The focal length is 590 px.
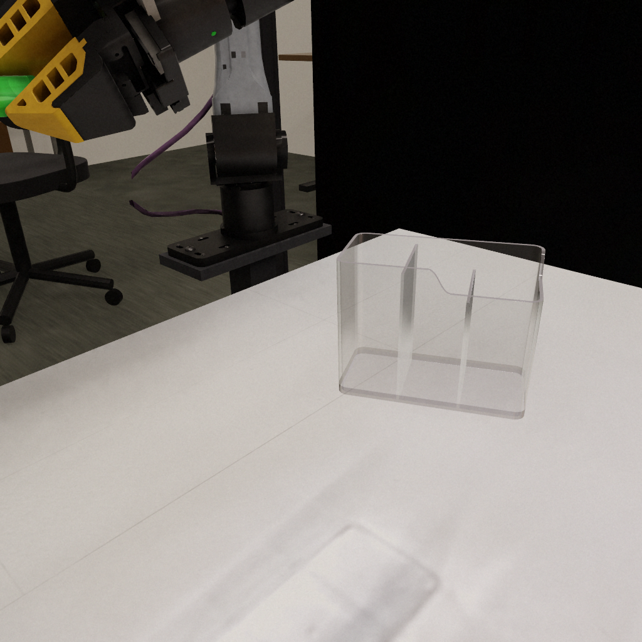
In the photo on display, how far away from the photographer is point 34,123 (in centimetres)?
34.7

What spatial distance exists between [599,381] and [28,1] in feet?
1.45

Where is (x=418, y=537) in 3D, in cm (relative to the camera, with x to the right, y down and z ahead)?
(5.0, 11.1, 30.3)

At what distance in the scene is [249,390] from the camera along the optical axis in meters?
0.43

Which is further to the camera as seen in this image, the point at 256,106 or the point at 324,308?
the point at 256,106

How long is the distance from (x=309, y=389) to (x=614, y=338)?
0.26 metres

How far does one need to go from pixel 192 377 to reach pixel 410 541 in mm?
215

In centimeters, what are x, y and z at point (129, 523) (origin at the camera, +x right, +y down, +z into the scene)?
(-10.2, 10.8, 31.6)

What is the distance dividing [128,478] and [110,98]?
221 millimetres

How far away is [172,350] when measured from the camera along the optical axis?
485 millimetres

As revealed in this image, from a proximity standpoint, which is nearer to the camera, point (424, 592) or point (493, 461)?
point (424, 592)

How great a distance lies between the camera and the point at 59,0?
33.3cm

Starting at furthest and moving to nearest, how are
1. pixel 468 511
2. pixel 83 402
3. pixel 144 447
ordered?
pixel 83 402 > pixel 144 447 > pixel 468 511

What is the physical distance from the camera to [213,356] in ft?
1.56

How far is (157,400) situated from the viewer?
0.42 metres

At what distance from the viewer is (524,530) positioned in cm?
30.6

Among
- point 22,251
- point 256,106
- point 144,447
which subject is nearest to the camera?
point 144,447

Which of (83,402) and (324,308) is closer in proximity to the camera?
(83,402)

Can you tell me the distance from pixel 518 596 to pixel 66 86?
34.9cm

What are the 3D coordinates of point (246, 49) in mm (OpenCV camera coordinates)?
(-76, -277, 606)

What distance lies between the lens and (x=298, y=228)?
29.06 inches

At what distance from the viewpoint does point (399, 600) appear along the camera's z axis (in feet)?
0.89

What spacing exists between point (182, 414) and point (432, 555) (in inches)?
7.62
